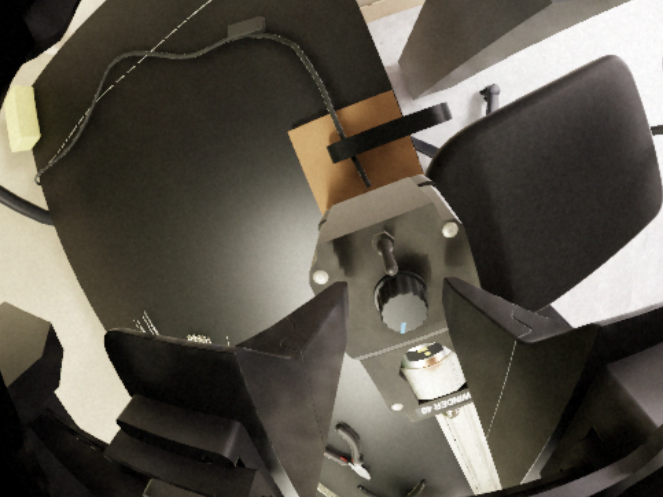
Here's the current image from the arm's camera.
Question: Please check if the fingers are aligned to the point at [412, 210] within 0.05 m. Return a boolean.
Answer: true

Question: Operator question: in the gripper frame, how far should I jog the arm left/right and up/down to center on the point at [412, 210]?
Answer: right by 0.006 m; up by 0.028 m

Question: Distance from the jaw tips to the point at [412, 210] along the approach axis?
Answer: 0.010 m

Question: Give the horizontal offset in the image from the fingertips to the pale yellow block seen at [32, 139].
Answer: left by 0.380 m

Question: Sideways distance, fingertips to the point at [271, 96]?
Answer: left by 0.080 m

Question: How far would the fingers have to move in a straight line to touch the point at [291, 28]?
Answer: 0.191 m

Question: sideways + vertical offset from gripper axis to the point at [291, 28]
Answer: left by 0.066 m; up by 0.135 m

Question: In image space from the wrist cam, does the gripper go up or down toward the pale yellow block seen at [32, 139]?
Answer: up

